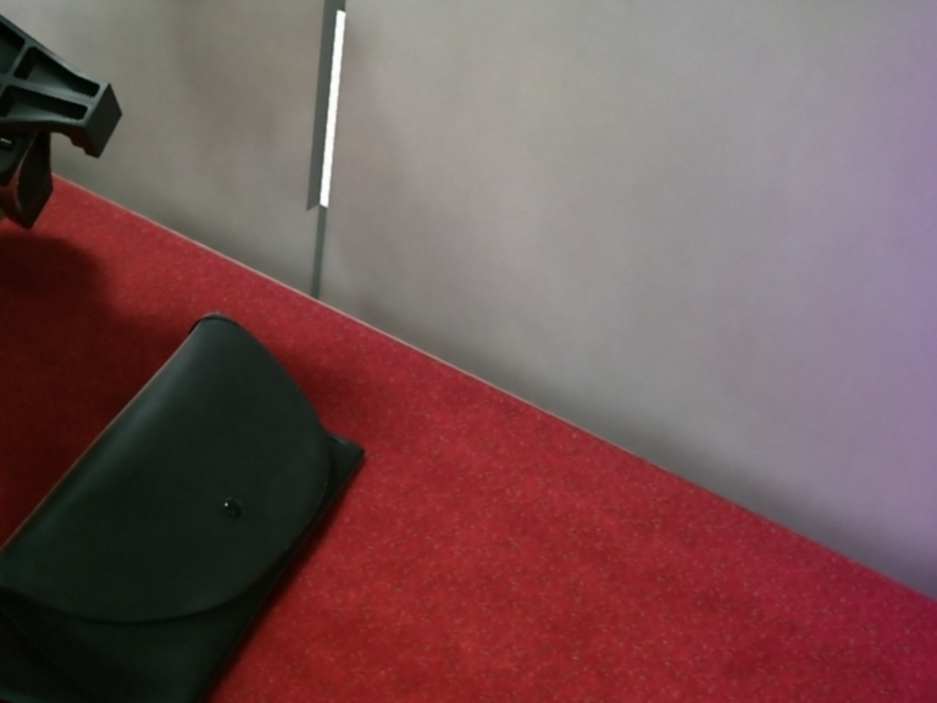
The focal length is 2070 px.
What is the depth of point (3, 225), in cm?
84.5
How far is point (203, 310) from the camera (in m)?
0.803
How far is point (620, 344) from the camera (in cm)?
77.2
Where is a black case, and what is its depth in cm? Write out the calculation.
Location: (138, 605)
Endpoints: (65, 473), (243, 632)
Span in pixels = √((243 - 65)² + (632 - 473)²) = 239 px
Actual span ≈ 7.4 cm
Depth = focal length · actual span / span in pixels = 2070 · 7.4 / 239 = 64.1 cm
